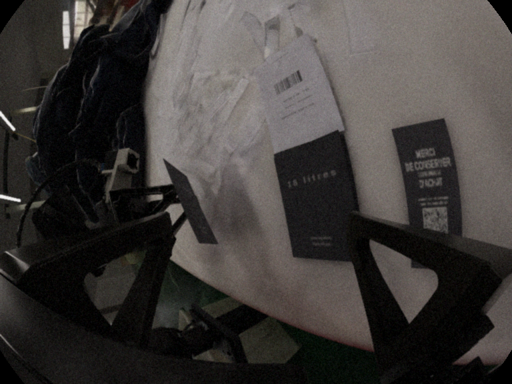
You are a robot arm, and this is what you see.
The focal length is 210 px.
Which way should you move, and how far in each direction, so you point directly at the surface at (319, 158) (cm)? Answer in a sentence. Lining up the fingers on the surface at (319, 158) means moving them 4.7 centimetres to the right and 1.3 centimetres up.
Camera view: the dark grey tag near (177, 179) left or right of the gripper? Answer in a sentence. In the photo, the dark grey tag near (177, 179) is found to the left of the gripper.
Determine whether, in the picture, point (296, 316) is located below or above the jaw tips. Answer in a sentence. In the picture, point (296, 316) is below the jaw tips.
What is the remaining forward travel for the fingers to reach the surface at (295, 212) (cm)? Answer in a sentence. Measured along the approach axis, the fingertips are short of the surface at (295, 212) by 7.7 centimetres.
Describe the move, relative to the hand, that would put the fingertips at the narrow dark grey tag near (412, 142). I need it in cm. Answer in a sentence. The hand-frame displacement from the fingertips to the narrow dark grey tag near (412, 142) is 9.5 centimetres to the right, 4.0 centimetres up and 2.5 centimetres forward.
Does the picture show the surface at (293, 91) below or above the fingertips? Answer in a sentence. The surface at (293, 91) appears above the fingertips in the picture.
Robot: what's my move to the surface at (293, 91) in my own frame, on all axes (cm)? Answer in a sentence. Using the gripper's own axes, the move from the fingertips to the surface at (293, 91) is 3.1 centimetres to the right, 6.5 centimetres up and 10.6 centimetres forward.
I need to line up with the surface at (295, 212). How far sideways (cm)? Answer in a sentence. The lateral move that lines the hand up with the surface at (295, 212) is 3.2 centimetres to the right.
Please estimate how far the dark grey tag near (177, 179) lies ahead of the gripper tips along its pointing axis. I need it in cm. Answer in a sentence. The fingertips would draw even with the dark grey tag near (177, 179) after a forward move of 13.0 centimetres.
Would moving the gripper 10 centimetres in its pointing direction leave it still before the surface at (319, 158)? Nope.
